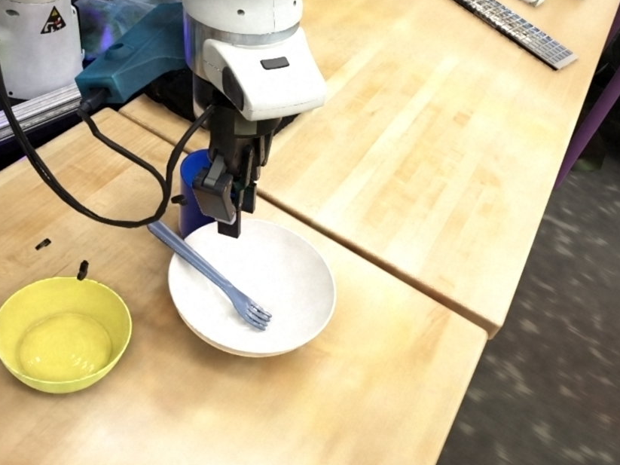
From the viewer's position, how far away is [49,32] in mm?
899

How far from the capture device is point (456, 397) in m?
0.750

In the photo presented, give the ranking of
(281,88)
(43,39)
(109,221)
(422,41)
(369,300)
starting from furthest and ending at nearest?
1. (422,41)
2. (43,39)
3. (369,300)
4. (109,221)
5. (281,88)

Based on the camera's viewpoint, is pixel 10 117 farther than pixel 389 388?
No

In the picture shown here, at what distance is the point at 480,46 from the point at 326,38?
1.174 feet

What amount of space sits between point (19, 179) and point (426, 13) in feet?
2.999

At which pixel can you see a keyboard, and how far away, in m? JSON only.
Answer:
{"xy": [505, 22], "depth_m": 1.431}

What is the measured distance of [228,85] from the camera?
486 mm

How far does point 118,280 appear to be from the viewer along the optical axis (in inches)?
29.42

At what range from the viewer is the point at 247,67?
474mm

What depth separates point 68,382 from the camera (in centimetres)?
60.5

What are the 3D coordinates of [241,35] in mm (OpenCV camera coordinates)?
(-48, -140, 475)

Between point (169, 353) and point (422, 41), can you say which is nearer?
point (169, 353)

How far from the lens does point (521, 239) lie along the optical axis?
3.174ft

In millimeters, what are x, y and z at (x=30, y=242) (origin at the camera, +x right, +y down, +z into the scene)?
(-304, 11, 753)

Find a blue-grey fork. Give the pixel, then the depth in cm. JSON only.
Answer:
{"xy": [163, 232], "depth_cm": 68.8}

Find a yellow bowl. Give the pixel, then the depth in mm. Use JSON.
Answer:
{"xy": [87, 329], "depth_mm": 688}

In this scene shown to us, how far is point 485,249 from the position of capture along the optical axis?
0.933 meters

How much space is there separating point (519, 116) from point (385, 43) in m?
0.292

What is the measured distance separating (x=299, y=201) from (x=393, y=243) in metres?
0.141
